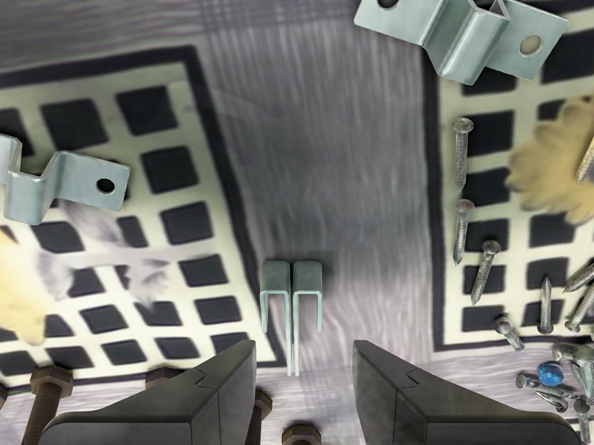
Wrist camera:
Euclidean distance the spot at <518, 260> to the bent metal hook seen at <305, 285>:
69 mm.
the screw seen at <462, 123> distance to camera:
173 mm.
distance camera to the grey metal bracket seen at <33, 189>:
172 mm.
range to the bent metal hook seen at <305, 285>:
202 mm.
sensor-to-spot at <208, 162> distance:
186 mm.
the spot at <162, 46> distance from lens:
163 mm.
